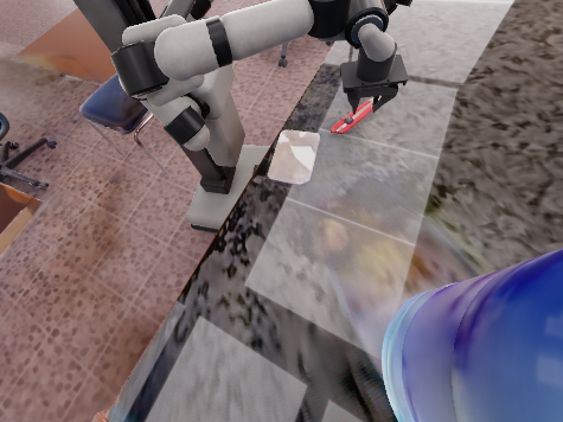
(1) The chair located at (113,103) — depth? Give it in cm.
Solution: Roughly 139.0 cm.
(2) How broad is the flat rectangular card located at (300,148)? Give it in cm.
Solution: Roughly 10.2 cm.
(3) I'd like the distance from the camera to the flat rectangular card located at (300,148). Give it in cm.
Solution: Roughly 66.0 cm.
